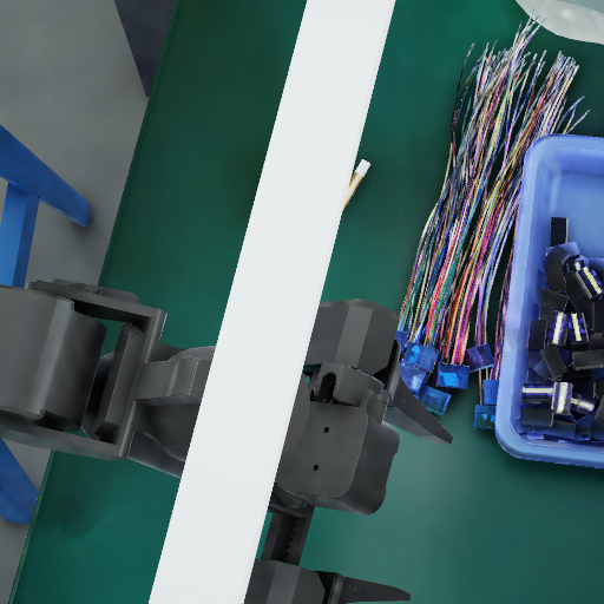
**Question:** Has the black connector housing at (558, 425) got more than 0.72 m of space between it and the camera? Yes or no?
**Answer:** yes

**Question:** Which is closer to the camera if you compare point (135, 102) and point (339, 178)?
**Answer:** point (339, 178)

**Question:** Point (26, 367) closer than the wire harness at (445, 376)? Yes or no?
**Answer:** yes

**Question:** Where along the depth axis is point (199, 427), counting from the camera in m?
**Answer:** 0.81 m

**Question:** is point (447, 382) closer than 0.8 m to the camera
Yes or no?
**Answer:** no

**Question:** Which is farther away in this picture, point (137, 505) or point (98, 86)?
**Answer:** point (98, 86)

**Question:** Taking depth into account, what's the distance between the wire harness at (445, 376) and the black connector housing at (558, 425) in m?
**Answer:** 0.09 m

